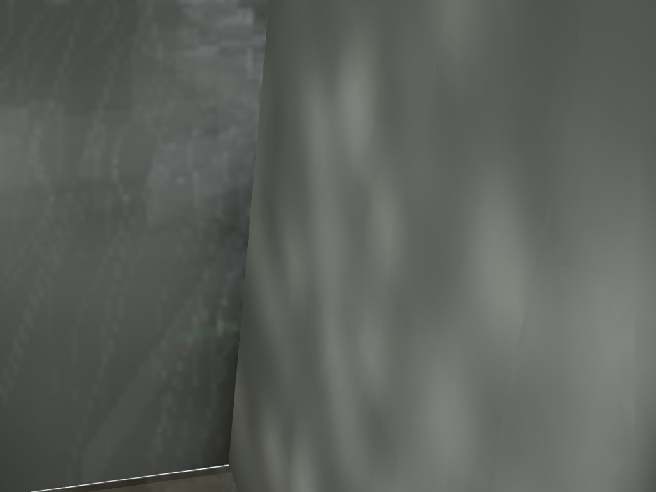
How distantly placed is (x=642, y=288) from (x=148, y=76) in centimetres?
150.9

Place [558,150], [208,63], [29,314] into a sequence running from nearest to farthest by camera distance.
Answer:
[558,150] < [208,63] < [29,314]

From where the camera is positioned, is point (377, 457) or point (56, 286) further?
point (56, 286)

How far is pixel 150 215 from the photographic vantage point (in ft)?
10.490

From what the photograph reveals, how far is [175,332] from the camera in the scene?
3388mm

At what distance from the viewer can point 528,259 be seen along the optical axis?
6.560ft

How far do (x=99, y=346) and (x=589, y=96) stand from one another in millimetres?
1773

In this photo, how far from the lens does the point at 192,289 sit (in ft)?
10.948

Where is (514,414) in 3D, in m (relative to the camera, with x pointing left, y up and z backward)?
(-0.248, -0.224, -2.084)

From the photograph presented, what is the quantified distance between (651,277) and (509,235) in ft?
1.196

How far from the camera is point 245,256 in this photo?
3.331m

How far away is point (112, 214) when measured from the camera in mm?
3167

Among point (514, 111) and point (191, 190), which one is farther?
point (191, 190)

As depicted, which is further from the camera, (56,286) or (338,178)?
(56,286)

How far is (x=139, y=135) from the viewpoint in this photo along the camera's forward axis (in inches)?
121.38

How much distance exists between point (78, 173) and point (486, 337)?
1.206 meters

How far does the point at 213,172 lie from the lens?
318.4 cm

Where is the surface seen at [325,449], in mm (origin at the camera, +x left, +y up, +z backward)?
(5, -378, -2915)

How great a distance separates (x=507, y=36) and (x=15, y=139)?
4.268ft

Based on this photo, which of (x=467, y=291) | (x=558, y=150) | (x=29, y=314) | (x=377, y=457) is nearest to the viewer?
(x=558, y=150)

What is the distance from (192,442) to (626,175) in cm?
202.5

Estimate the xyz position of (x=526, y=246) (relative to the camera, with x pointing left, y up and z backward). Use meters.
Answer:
(-0.253, -0.001, -2.003)

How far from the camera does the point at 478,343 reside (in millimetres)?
2178
